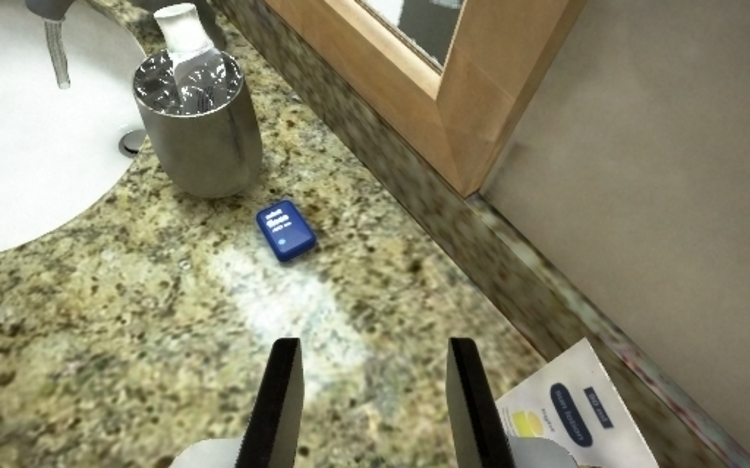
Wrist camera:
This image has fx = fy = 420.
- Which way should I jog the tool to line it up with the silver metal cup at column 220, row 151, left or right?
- Left for the silver metal cup at column 220, row 151.
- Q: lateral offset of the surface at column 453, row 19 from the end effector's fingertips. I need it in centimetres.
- Should be 5.0 cm right.
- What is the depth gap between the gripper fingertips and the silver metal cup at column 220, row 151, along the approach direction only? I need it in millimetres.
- That'd be 234 mm.
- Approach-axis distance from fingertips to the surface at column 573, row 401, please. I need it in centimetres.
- Close to 5.8 cm.
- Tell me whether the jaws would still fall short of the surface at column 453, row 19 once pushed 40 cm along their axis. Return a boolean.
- false
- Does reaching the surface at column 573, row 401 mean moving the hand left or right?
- My answer: right.
